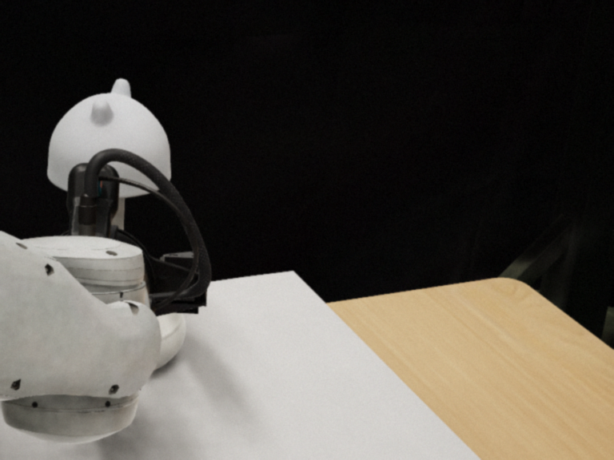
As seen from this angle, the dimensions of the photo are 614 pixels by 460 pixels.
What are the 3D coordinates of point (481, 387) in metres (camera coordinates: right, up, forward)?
(0.139, -0.126, 1.050)

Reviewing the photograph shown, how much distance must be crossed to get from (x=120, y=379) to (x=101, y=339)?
0.028 meters

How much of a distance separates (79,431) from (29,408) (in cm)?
2.9

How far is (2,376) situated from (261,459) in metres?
0.310

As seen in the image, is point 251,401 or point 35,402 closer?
point 35,402

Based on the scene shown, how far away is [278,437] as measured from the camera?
0.919m

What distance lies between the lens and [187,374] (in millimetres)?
986

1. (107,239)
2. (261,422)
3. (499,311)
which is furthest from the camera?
(499,311)

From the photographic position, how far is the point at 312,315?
1.087 meters

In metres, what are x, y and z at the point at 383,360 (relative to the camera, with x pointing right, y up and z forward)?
(0.062, -0.106, 1.075)

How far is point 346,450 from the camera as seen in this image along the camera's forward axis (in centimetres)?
91.2

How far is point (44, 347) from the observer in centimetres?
63.0

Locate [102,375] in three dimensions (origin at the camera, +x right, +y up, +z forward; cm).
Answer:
(-10.2, -7.3, 66.0)

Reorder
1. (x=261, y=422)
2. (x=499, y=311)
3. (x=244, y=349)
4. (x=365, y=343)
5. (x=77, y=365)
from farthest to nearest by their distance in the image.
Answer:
(x=499, y=311)
(x=365, y=343)
(x=244, y=349)
(x=261, y=422)
(x=77, y=365)

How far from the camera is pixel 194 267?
78.3 cm

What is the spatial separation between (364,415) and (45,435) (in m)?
0.320

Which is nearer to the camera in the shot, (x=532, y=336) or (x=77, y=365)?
(x=77, y=365)

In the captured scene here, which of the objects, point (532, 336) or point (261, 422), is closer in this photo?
point (261, 422)

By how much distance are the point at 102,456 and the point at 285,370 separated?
178 mm

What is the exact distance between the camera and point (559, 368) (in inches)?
42.90

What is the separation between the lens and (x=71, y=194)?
0.821 m

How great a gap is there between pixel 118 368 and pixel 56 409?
4.3 cm

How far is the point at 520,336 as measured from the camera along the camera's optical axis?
3.724ft
